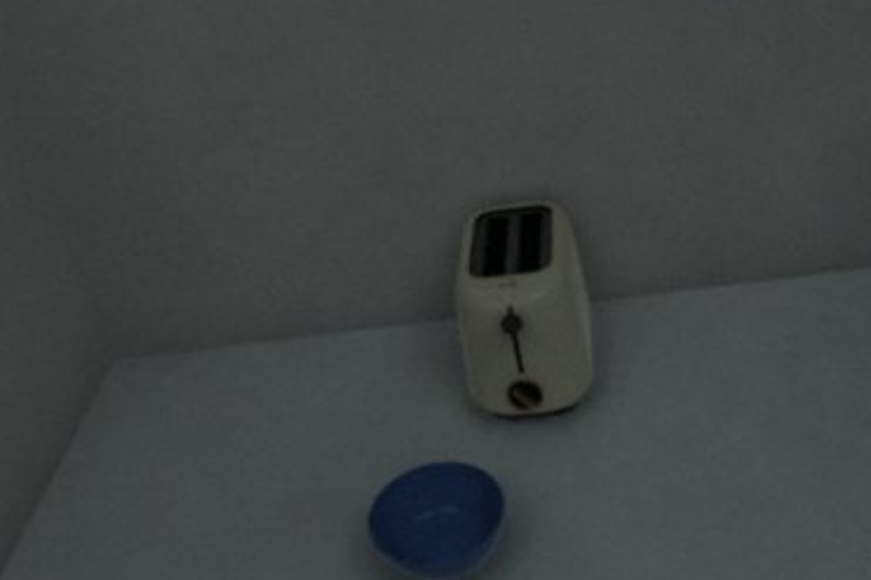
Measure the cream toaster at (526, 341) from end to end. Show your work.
Real span ≈ 24.6 cm
Endpoints: (510, 204), (536, 417)
Apparent span = √((536 − 510)² + (417 − 204)²) = 215 px
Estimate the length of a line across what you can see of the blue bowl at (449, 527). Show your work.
Real span ≈ 12.3 cm
Endpoints: (369, 522), (501, 522)
Apparent span = 501 − 369 = 132 px
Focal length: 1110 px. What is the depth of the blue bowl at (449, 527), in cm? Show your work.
Depth = focal length × real span / apparent span = 1110 × 12.3 / 132 = 103.4 cm
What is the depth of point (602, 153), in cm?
124.0
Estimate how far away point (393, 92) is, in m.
1.235
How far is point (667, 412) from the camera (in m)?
1.138
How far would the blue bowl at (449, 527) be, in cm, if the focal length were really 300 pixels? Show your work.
Depth = focal length × real span / apparent span = 300 × 12.3 / 132 = 28.0 cm
